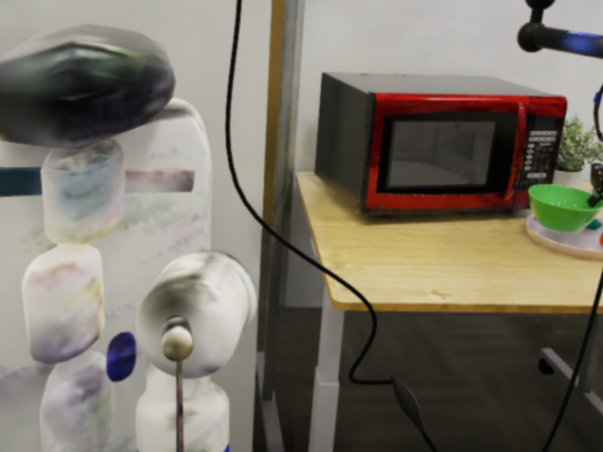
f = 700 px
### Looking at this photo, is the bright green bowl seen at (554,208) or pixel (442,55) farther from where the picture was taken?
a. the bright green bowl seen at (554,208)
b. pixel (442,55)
b.

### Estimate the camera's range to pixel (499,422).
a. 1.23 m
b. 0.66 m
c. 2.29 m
c.

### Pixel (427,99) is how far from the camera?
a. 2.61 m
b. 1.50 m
b.

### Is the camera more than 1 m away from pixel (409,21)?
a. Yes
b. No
a.

